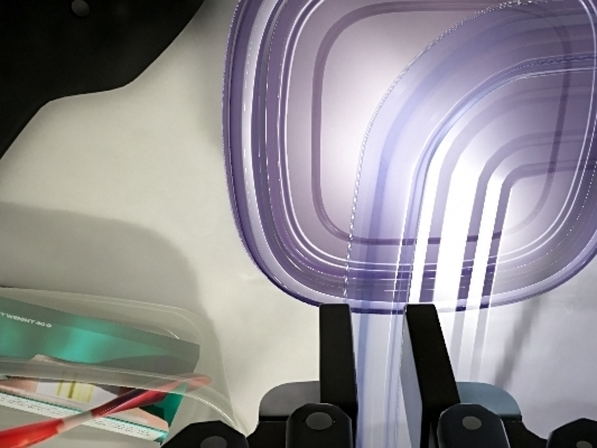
**Check whether the spot at pixel (x=161, y=139) lies at a greater depth than the spot at pixel (x=437, y=429). (yes/no)**
Yes

**the depth at the red utensil @ (x=6, y=438) (centimeters)?**
Around 29.1 centimetres

**For the spot at pixel (x=19, y=262) and the spot at pixel (x=352, y=343), whose distance to the camera is larger?**
The spot at pixel (x=19, y=262)

**Can you measure the spot at pixel (x=161, y=139) to the red utensil @ (x=6, y=438) (centimeters)?**
Around 13.0 centimetres

**From where this photo was taken, how far away is the spot at pixel (x=110, y=263) (centimeters)?**
Around 31.8 centimetres

